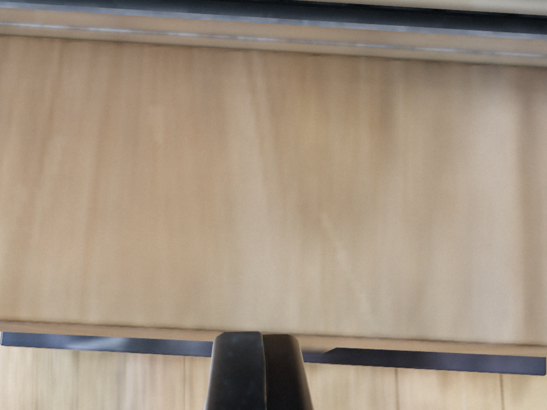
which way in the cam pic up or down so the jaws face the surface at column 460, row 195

up

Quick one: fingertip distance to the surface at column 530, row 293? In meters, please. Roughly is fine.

0.09

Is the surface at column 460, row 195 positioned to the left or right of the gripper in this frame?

right

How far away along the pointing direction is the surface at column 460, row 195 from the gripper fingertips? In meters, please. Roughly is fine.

0.07

